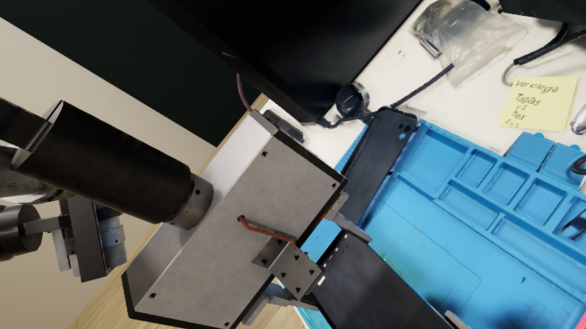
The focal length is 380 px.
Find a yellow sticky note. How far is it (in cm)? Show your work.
Position in the image: (545, 110)
Edge pixels: (507, 97), (570, 103)
Size in the image = sqrt((570 - 507)^2 + (103 - 97)^2) = 63 px
Physical size: about 7.2 cm
Distance = focal length * physical size / size in the image = 380 * 7.2 / 63 = 43.4 cm
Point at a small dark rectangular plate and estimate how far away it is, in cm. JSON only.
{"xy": [568, 231], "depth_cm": 36.5}
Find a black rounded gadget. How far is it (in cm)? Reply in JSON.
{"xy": [346, 100], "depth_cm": 64.4}
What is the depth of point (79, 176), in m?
0.198
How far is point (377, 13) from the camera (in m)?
0.660
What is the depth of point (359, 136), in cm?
60.4
